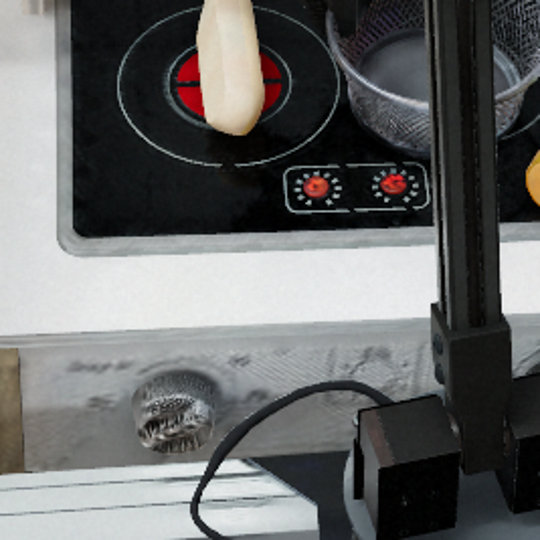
sensor-to-beige elongated block seen at (235,63) distance = 1.4 m.
the control knob seen at (162,403) depth from viewpoint = 1.4 m.
